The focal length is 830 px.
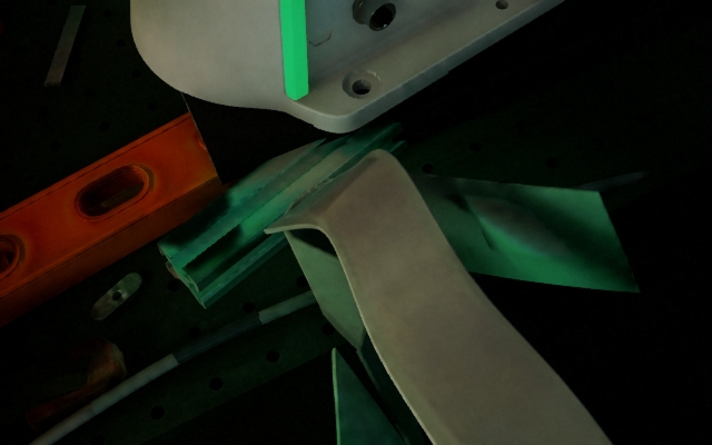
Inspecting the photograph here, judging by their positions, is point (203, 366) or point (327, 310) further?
point (203, 366)

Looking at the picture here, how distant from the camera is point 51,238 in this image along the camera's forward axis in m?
0.359

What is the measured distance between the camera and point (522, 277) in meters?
0.320

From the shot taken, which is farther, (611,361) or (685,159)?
(685,159)

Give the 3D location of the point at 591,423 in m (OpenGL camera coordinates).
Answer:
(0.063, -0.054, -0.223)

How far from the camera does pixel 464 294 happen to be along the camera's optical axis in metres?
0.255

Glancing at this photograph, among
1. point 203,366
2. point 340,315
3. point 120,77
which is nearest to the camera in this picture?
point 340,315

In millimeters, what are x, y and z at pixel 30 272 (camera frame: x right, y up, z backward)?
(-138, -21, -351)

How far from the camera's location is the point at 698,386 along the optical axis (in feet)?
0.778

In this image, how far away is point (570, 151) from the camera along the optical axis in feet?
1.256

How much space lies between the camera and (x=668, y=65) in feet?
1.333

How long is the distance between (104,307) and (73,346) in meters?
0.020

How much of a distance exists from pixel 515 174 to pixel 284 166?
10.5 cm

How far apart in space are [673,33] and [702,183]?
82 millimetres

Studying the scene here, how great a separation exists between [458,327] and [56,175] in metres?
0.238

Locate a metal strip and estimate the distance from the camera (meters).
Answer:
(63,58), 0.437 meters

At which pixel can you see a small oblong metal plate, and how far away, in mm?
(104,310), 353 mm

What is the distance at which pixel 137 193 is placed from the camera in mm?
374

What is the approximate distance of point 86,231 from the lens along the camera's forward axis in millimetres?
360
